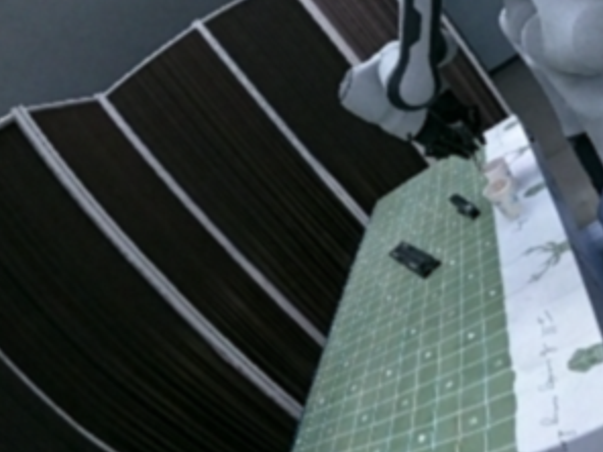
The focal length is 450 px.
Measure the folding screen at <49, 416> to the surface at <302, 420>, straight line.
roughly 0.59 m

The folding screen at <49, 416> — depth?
roughly 0.86 m

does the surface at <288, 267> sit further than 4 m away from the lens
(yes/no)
no

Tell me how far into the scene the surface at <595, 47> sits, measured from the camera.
roughly 0.46 m

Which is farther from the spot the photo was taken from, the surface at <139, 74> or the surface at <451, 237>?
the surface at <139, 74>

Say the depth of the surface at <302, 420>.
roughly 0.99 m

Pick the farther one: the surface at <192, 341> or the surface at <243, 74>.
the surface at <243, 74>

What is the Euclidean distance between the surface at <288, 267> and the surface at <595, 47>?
roughly 1.54 m

